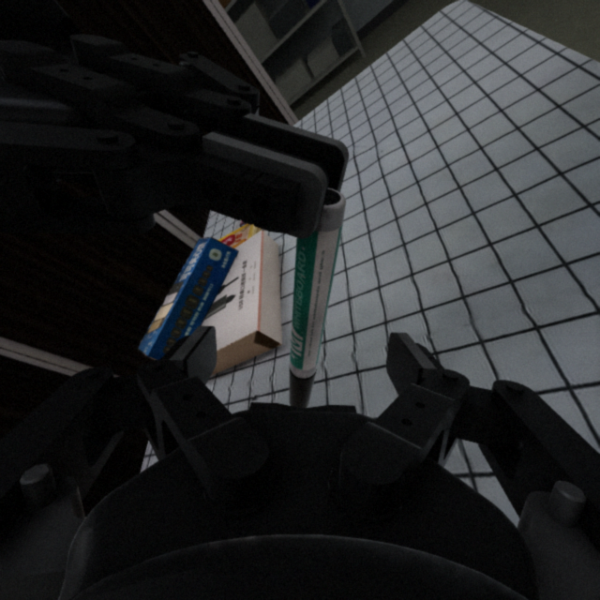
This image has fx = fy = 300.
* **point (x=337, y=341) observed depth:** 34.5cm
* **depth at the blue long box located at (x=205, y=277):** 47.0cm
* **distance the cylinder located at (x=301, y=396) to the marker located at (x=309, y=260):** 10.5cm
* **range the white cardboard box located at (x=246, y=320) to the blue long box located at (x=205, y=277):** 12.4cm
* **the white cardboard box located at (x=246, y=320)/the cylinder located at (x=301, y=396) farther from lens:** the white cardboard box
* **the marker located at (x=309, y=260) distance from lens:** 10.8cm
* **point (x=572, y=548) distance to camera:** 5.8cm
* **distance from camera to point (x=330, y=145):** 9.4cm
